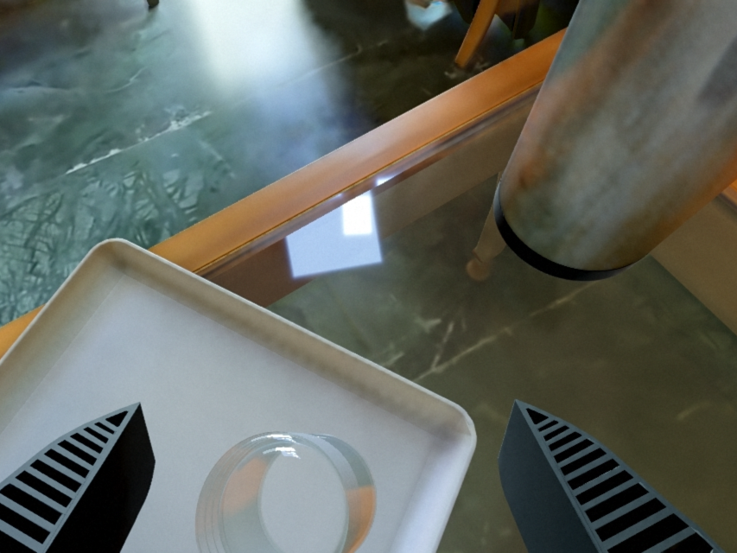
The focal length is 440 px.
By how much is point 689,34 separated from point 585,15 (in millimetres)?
48

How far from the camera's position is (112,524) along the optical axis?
98 millimetres

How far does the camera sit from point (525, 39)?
0.941m

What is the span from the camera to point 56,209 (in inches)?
30.91

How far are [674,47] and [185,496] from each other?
0.310m

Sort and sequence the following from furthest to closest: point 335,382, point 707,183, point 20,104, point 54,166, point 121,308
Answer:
point 20,104 → point 54,166 → point 121,308 → point 335,382 → point 707,183

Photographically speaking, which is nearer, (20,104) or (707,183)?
(707,183)

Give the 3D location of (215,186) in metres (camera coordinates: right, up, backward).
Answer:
(-0.285, 0.167, -0.801)

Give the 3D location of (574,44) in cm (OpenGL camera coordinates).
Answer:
(9.0, 10.1, -19.9)

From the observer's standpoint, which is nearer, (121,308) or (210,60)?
(121,308)

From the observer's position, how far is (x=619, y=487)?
0.094 meters

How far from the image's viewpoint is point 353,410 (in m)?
0.269

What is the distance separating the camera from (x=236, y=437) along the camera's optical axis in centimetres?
26.3

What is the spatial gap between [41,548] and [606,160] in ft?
0.781

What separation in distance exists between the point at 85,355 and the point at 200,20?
98.1cm

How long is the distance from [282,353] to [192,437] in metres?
0.073

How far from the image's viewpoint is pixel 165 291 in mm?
302

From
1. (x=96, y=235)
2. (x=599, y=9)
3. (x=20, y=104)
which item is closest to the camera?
(x=599, y=9)

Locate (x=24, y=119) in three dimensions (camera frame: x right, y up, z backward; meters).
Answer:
(-0.722, 0.329, -0.880)

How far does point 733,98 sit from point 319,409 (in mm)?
239

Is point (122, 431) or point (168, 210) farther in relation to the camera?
point (168, 210)

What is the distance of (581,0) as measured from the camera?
0.196 meters

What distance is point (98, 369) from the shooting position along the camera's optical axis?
0.919 feet
